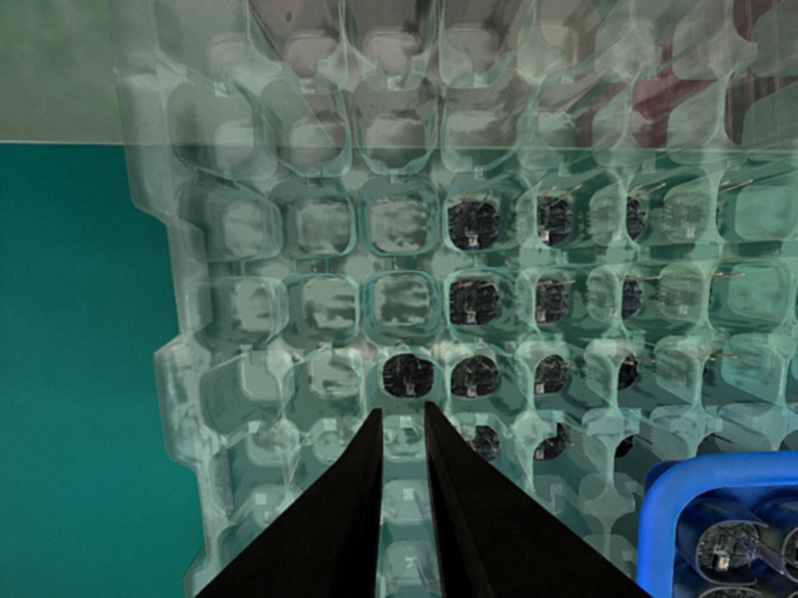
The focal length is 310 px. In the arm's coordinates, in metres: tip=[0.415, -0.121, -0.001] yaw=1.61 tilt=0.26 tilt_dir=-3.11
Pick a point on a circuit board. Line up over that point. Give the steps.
Circuit board: at (476, 310)
Spot straight below the gripper: (402, 385)
Error right in the picture ≈ 0.033 m
Error up in the picture ≈ 0.033 m
Picture right, in the arm's axes = (cos(yaw), sin(yaw)) = (cos(1.61), sin(1.61)) = (-0.039, 0.999)
Picture up, in the arm's axes = (-sin(yaw), cos(yaw)) = (-0.999, -0.039)
Move = error right × picture right + error up × picture up = 0.033 × (-0.039, 0.999) + 0.033 × (-0.999, -0.039) = (-0.034, 0.032) m
Target = tip + move = (0.415, -0.121) + (-0.034, 0.032) = (0.381, -0.089) m
Distance to move = √((-0.034)² + 0.032²) = 0.047 m
Lined up before moving (within 0.02 m)? 0.047 ≥ 0.02, so no
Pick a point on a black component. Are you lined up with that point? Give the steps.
Black component: at (555, 213)
Spot straight below the gripper: (402, 385)
Error right in the picture ≈ 0.066 m
Error up in the picture ≈ 0.073 m
Picture right, in the arm's axes = (cos(yaw), sin(yaw)) = (cos(1.61), sin(1.61)) = (-0.039, 0.999)
Picture up, in the arm's axes = (-sin(yaw), cos(yaw)) = (-0.999, -0.039)
Move = error right × picture right + error up × picture up = 0.066 × (-0.039, 0.999) + 0.073 × (-0.999, -0.039) = (-0.076, 0.063) m
Target = tip + move = (0.415, -0.121) + (-0.076, 0.063) = (0.339, -0.058) m
Distance to move = √((-0.076)² + 0.063²) = 0.099 m
Lined up (within 0.02 m)? 0.099 ≥ 0.02, so no
